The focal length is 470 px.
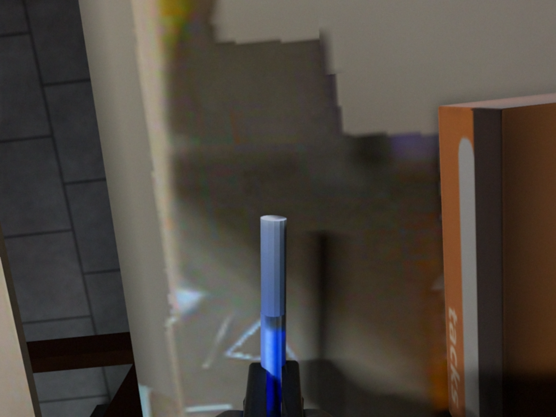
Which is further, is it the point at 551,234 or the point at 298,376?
the point at 298,376

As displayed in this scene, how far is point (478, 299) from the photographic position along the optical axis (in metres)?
0.161

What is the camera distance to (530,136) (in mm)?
130

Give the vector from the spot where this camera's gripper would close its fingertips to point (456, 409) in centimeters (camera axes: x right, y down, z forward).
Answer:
(7.7, 1.7, 1.7)

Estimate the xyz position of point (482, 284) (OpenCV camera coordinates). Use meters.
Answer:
(0.068, 0.025, 0.156)

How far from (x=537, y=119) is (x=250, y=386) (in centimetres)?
12.3

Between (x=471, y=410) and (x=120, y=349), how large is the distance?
2.067ft

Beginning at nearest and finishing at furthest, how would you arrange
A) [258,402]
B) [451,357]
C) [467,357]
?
[258,402], [467,357], [451,357]

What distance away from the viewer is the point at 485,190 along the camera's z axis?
0.145 meters

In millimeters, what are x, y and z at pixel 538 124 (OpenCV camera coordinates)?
(72, -23, 130)

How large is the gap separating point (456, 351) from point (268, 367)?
7.8 cm

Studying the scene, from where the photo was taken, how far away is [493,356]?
0.154m

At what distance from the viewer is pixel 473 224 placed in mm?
158

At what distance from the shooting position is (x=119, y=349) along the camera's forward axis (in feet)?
2.327

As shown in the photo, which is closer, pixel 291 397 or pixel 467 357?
pixel 291 397

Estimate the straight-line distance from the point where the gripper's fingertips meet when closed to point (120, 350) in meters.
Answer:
0.593

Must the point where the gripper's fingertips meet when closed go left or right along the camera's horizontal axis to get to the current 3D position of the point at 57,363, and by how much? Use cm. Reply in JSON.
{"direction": "left", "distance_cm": 33.2}

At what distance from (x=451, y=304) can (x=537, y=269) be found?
5.7cm

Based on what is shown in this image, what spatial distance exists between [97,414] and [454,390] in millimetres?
1047

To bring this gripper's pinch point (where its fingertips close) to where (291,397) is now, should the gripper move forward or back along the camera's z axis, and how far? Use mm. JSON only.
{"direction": "back", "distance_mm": 27}

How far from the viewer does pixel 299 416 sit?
0.480ft

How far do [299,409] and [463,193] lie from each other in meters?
0.091

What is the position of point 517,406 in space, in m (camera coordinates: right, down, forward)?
(0.076, 0.063, 0.149)

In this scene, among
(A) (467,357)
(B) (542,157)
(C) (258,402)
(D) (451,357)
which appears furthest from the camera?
(D) (451,357)

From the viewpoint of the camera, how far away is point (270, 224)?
161 millimetres

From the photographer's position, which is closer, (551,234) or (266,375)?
(551,234)

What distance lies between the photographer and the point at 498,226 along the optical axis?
13.9 centimetres
